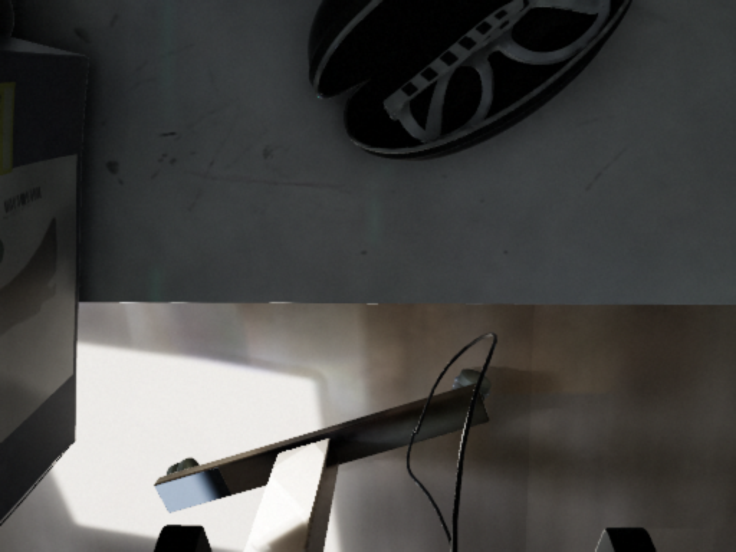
- What distance separates point (559, 437) from the camera? I need it in centimeters. Roughly is fine.
= 104
- What's the distance from my viewpoint to point (252, 125)? I need it in centimeters. Roughly is fine.
= 31
- From this vantage point, how far off is point (559, 26)? I need it in centimeters. Roughly is fine.
= 27
- Report the depth value at point (536, 131). I need it in centimeters. Roughly is fine.
= 30
